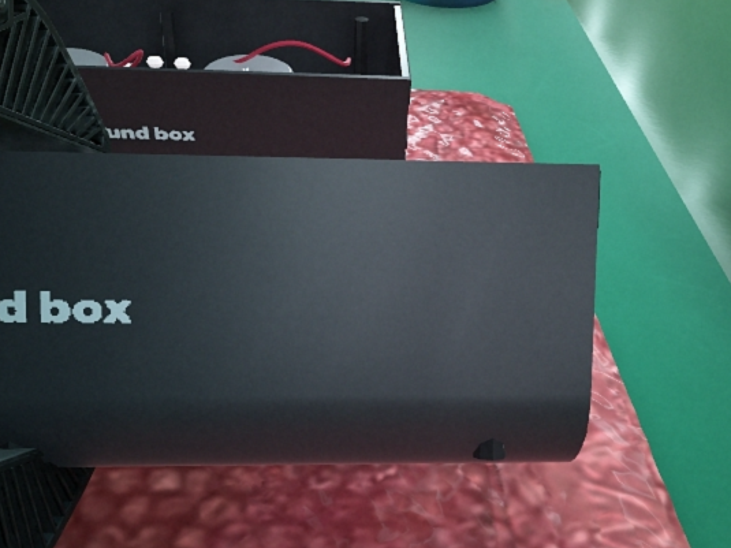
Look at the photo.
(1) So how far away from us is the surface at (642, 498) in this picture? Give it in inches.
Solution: Somewhere near 9.5 in.
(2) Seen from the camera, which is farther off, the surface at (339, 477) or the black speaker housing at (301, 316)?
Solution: The surface at (339, 477) is further away.
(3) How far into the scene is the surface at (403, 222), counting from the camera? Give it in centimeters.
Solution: 15.5 cm from the camera.
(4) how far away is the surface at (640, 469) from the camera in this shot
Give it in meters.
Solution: About 0.251 m from the camera.
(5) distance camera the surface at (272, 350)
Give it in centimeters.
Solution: It's about 15.6 cm away.
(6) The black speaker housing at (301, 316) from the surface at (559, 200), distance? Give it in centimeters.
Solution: Close to 5.3 cm.
